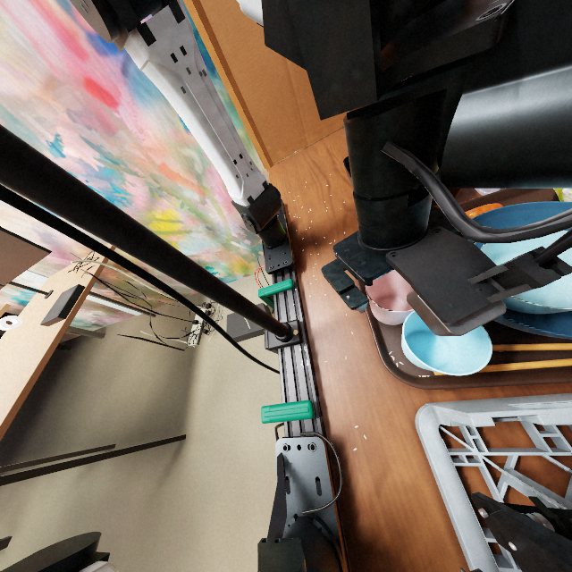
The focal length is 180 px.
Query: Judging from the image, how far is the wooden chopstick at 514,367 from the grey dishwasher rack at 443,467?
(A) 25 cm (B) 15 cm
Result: B
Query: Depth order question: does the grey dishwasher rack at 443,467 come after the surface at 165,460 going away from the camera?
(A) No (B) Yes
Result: A
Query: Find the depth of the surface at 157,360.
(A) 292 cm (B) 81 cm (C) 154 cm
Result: C
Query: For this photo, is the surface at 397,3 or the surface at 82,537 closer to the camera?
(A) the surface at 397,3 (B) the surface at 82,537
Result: A
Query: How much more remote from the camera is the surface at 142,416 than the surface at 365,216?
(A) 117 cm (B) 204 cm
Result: A
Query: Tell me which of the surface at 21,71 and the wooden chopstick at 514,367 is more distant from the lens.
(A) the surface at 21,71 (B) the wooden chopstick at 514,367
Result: A
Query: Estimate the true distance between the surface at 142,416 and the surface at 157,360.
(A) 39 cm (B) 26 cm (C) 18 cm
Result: A
